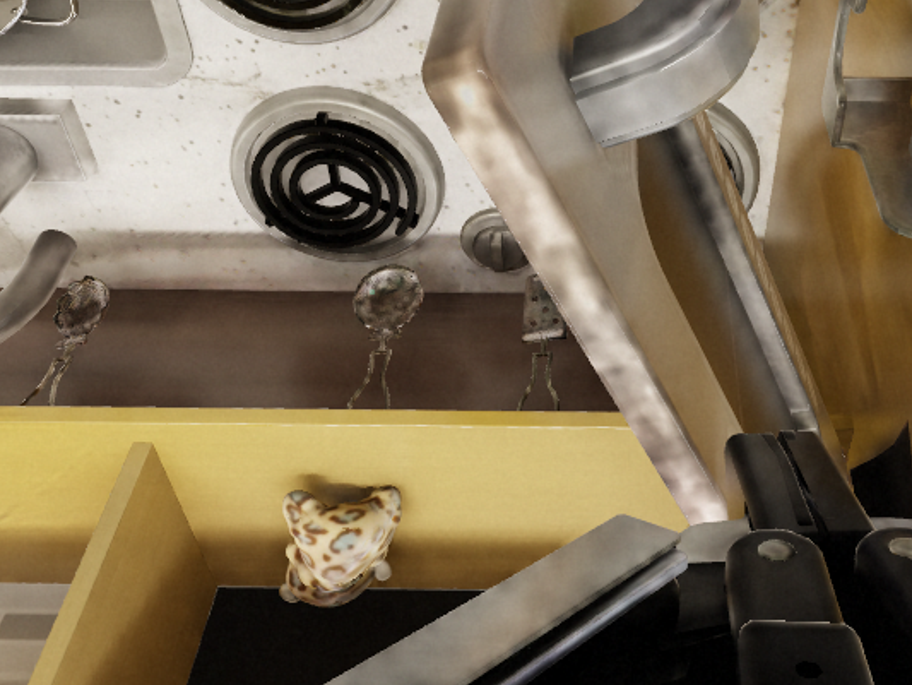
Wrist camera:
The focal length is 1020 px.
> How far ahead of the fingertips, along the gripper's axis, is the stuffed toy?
238 mm.
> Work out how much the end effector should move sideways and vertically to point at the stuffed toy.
That's 138 mm to the left and 150 mm down.
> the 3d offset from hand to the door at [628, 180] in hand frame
About 23 mm to the left, 46 mm up and 32 mm forward.
